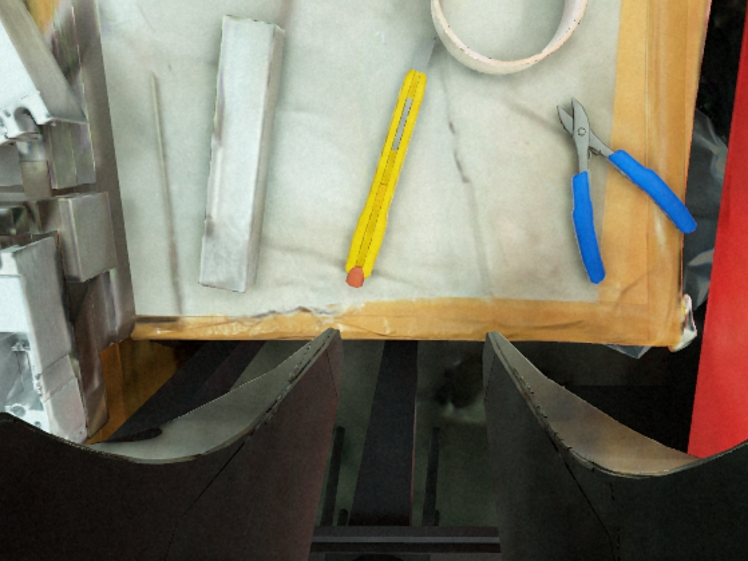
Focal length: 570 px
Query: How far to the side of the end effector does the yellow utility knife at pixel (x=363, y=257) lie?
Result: 0.044 m to the left
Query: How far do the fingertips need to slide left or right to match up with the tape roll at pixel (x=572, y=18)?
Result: 0.081 m to the right
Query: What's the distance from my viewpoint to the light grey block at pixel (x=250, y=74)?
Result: approx. 0.343 m
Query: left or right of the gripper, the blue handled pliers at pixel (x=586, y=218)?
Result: right
